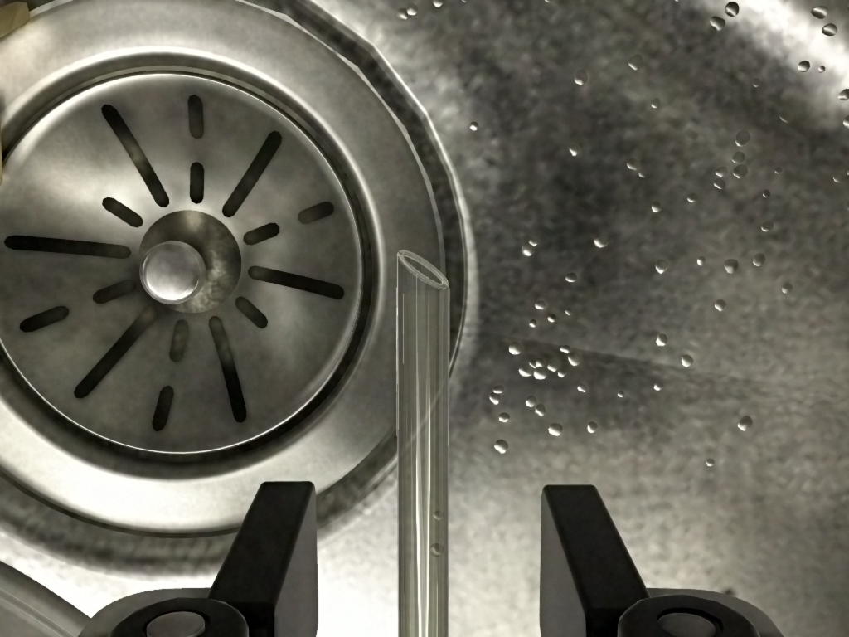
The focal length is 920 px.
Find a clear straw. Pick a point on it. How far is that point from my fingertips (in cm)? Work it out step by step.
Where the fingertips would meet: at (430, 555), depth ≈ 12.5 cm
Clear straw: at (413, 419), depth ≈ 17.7 cm
Forward = object depth − fingertip depth = 17.7 − 12.5 = 5.2 cm
Right of the fingertips ≈ -0.3 cm
Down from the fingertips ≈ -1.3 cm
Straight-line distance = √(forward² + right² + down²) = √(5.2² + (-0.3)² + (-1.3)²) = 5.4 cm
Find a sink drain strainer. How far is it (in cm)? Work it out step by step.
Pixel: (168, 281)
Edge pixels: (182, 71), (182, 455)
Apparent size = 455 − 71 = 384 px
Actual size ≈ 8.1 cm
Distance = focal length × actual size ÷ apparent size = 920 × 8.1 ÷ 384 = 19.4 cm
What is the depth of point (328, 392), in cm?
19.8
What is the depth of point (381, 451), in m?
0.194
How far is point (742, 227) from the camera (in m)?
0.178
